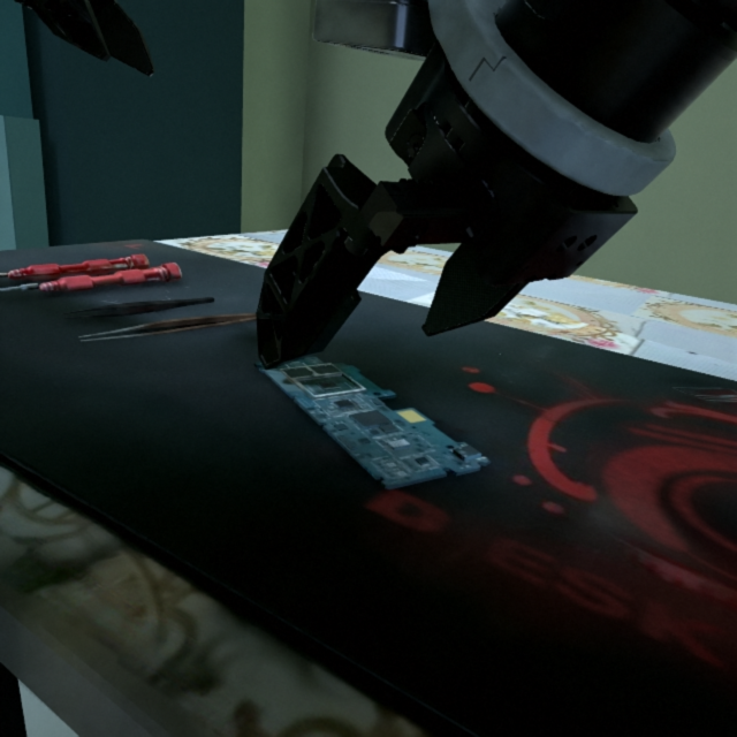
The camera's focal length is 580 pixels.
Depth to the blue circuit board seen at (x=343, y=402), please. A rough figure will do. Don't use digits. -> Twenty-five centimetres.
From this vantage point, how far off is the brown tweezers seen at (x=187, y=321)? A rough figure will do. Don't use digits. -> Thirty-three centimetres.
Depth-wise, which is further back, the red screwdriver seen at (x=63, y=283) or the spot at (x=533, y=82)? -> The red screwdriver seen at (x=63, y=283).
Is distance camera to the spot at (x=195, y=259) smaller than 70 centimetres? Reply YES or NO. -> YES.
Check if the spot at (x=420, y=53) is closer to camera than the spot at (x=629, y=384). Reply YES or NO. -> YES.
